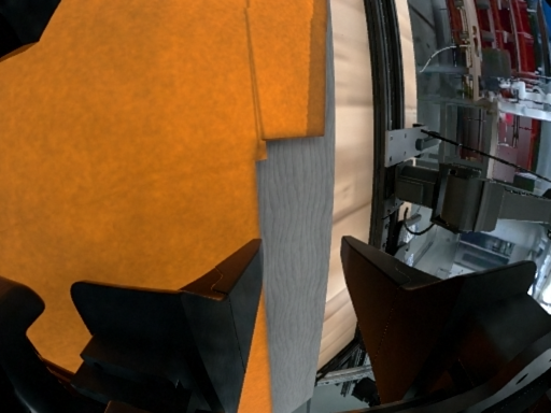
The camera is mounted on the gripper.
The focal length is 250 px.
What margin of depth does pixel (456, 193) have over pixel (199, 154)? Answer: roughly 150 mm
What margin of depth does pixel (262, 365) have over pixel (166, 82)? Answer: roughly 85 mm
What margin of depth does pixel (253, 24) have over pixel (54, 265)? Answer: roughly 28 mm
